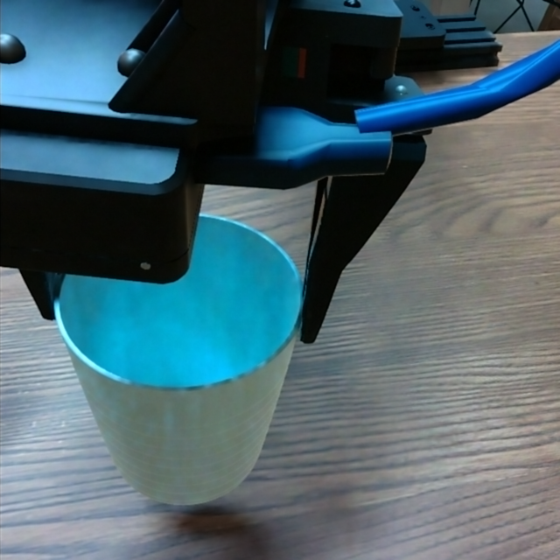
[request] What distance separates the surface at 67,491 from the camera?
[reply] It's roughly 31.9 centimeters from the lens.
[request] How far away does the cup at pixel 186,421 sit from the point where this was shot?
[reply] About 22.1 centimeters.
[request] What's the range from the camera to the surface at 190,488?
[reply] About 25.8 centimeters.
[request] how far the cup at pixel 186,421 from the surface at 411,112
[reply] Straight line: 12.6 centimeters.
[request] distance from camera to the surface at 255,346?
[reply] That's 28.2 centimeters.
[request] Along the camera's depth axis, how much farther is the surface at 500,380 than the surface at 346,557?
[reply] by 7.3 centimeters
